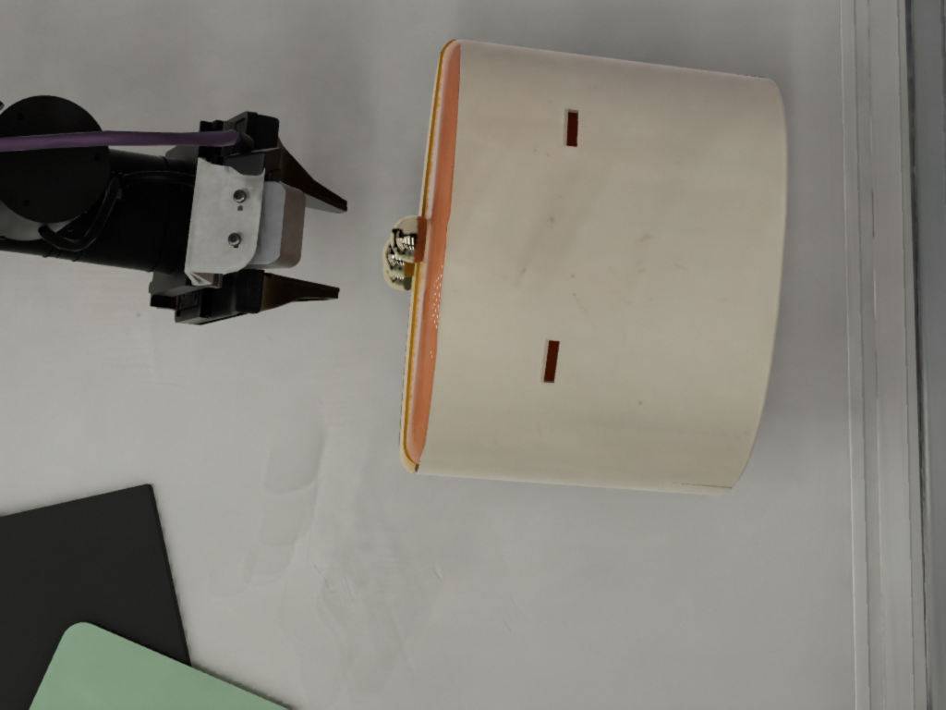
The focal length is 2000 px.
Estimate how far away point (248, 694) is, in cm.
118.3
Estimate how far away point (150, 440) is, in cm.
119.7
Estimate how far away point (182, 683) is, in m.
1.180
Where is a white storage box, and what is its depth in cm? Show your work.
Position in the image: (656, 172)
Endpoints: (562, 484), (601, 57)
Apparent size = sqrt((601 - 562)**2 + (484 - 57)**2) = 429 px
Physical size ~ 21.8 cm
Distance = focal length * physical size / apparent size = 2000 * 21.8 / 429 = 101.6 cm
